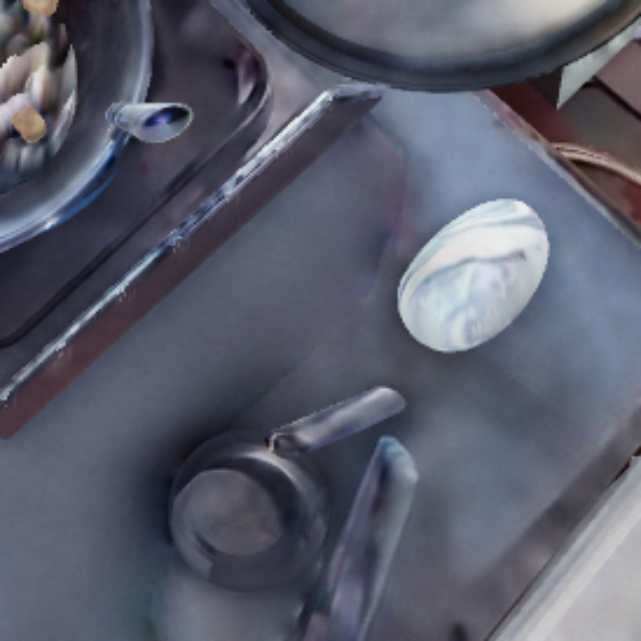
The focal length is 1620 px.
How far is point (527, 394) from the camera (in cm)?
109.6
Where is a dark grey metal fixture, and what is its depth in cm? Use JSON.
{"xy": [242, 536], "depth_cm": 105.5}
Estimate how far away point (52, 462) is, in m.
1.142
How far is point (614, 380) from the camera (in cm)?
108.8
